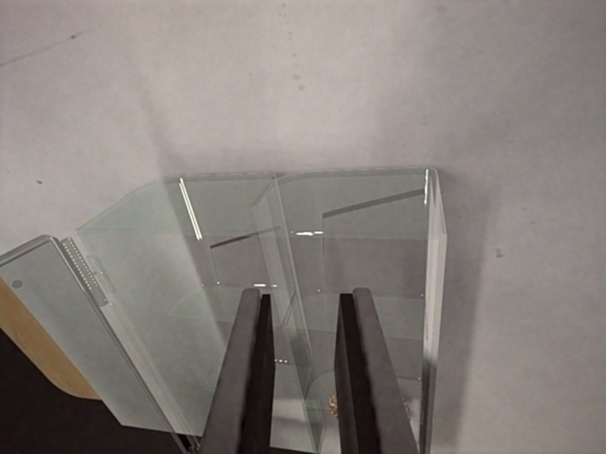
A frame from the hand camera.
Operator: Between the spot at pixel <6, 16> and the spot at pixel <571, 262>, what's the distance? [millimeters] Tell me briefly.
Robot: I get 232 millimetres.
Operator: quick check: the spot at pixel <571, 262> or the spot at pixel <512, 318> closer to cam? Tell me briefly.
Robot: That's the spot at pixel <571, 262>.
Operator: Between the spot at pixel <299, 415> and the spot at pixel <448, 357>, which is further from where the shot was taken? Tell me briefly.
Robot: Probably the spot at pixel <299, 415>.
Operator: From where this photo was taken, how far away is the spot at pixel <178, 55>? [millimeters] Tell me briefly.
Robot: The depth is 127 millimetres.
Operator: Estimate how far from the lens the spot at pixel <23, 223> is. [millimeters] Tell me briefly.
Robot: Maybe 200 millimetres.
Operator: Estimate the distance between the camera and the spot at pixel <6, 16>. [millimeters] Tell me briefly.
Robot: Somewhere near 135 millimetres.
